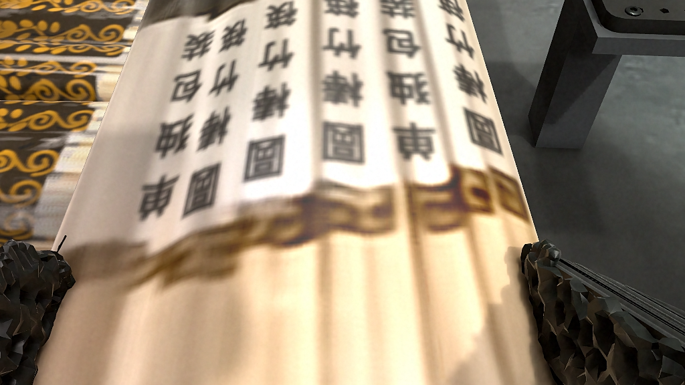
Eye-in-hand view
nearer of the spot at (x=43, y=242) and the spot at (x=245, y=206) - The spot at (x=245, y=206)
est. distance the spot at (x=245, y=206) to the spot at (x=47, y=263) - 2.8 centimeters
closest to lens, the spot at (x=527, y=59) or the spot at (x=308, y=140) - The spot at (x=308, y=140)
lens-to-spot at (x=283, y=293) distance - 8.1 centimeters
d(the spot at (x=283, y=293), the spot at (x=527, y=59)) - 61.8 centimeters
